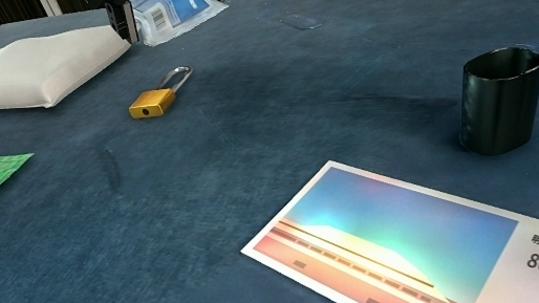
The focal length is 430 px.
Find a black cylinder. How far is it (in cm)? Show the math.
Pixel: (513, 102)
Edges: (488, 156), (507, 47)
Apparent span = sqrt((507 - 488)**2 + (156 - 47)**2) = 111 px
Actual span ~ 6.2 cm
Distance from the camera = focal length * actual span / apparent span = 430 * 6.2 / 111 = 24.0 cm
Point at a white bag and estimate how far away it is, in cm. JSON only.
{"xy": [45, 78], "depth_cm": 48.7}
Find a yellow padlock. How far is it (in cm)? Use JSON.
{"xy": [155, 103], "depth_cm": 40.2}
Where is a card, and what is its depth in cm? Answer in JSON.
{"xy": [461, 297], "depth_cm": 18.7}
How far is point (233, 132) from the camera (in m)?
0.35
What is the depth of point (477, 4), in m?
0.41
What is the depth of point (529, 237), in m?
0.20
